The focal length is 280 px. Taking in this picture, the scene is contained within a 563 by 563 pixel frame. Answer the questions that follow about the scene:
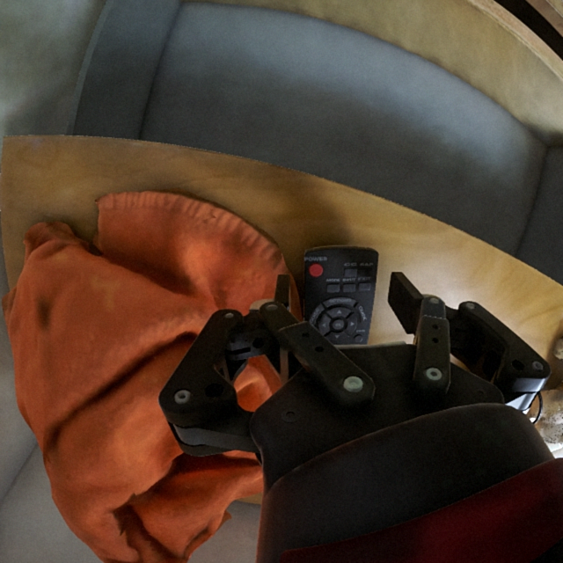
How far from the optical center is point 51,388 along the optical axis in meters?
0.110

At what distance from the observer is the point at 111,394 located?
121mm

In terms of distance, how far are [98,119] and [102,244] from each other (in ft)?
0.667

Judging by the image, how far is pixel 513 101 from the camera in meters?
0.268

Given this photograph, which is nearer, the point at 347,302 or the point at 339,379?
the point at 339,379

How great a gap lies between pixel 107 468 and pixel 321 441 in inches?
5.14

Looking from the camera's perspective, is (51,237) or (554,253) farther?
(554,253)

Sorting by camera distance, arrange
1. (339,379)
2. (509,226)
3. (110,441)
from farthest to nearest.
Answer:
(509,226)
(110,441)
(339,379)

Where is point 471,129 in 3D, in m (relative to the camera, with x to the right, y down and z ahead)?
(0.312, -0.250, 0.333)

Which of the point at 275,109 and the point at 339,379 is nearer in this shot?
the point at 339,379

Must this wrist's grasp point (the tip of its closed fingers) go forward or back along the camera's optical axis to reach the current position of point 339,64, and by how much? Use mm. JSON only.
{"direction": "forward", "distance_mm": 140}

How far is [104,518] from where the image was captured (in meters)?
0.109

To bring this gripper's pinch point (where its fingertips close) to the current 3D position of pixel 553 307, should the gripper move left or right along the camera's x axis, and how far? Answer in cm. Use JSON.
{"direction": "right", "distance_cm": 26.9}

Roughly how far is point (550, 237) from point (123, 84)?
0.714 m

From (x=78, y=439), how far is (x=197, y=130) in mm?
397

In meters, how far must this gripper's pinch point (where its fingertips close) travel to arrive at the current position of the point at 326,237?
0.035

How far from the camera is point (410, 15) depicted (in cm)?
20.1

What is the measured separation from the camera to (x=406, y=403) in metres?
0.070

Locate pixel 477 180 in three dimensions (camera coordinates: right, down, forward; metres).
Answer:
(0.331, -0.170, 0.366)

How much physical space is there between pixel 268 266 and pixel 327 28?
0.385m

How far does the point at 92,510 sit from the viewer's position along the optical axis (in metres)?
0.102

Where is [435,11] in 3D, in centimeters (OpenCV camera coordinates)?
(17.7, -31.1, 17.3)

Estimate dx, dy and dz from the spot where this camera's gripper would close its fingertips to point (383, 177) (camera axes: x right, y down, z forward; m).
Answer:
(0.116, -0.159, 0.206)

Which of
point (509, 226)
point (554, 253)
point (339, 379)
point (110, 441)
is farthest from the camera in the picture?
point (509, 226)

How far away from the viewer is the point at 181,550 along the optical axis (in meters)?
0.143

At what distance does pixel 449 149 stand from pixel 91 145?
46.7cm

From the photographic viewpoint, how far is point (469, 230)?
1.312ft
